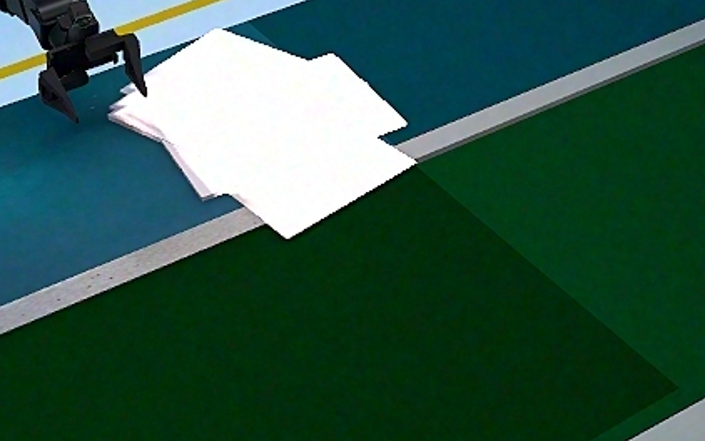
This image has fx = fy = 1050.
What depth would a depth sensor at the camera report for the spot at column 71, row 316? I need it in m. Just the number. -> 1.21
What depth would a depth sensor at the camera report for the spot at column 348, row 157? I need it in m. Just the number. -> 1.39
What depth would a depth sensor at the camera report for the spot at column 261, row 40? I need it in m. Just the number. -> 1.64
What depth would a depth sensor at the camera report for the spot at column 375, row 0? I need it in m. Just the number. -> 1.72
What depth would a depth sensor at the camera report for the spot at column 319, row 64? I need it in m. Just the number. -> 1.57
What depth would a depth sensor at the camera report for the spot at column 478, row 231? I need it in m. Just the number. -> 1.28
